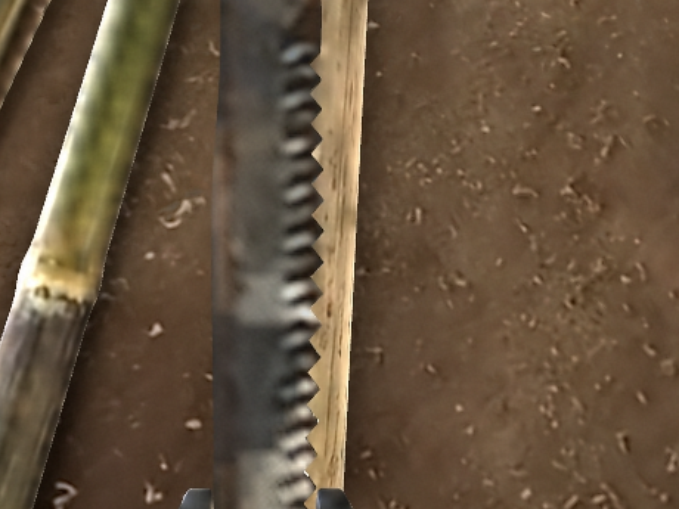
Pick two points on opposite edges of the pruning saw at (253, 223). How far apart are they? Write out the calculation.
Actual size ≈ 1.9 cm
Opposite edges: (211, 223), (320, 224)
Apparent size = √((320 − 211)² + (224 − 223)²) = 109 px
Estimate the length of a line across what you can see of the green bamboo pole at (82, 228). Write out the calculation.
Actual size ≈ 2.8 cm
Opposite edges: (40, 215), (111, 238)
Apparent size = √((111 − 40)² + (238 − 215)²) = 75 px
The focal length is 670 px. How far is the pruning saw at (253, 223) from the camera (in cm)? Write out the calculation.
Distance = focal length × actual size / apparent size = 670 × 1.9 / 109 = 11.7 cm
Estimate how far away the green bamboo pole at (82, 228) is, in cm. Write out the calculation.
Distance = focal length × actual size / apparent size = 670 × 2.8 / 75 = 25.0 cm
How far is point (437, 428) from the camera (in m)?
0.238
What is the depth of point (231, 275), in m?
0.117
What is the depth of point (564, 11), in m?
0.284
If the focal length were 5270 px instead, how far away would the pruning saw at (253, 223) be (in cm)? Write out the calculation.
Distance = focal length × actual size / apparent size = 5270 × 1.9 / 109 = 91.9 cm
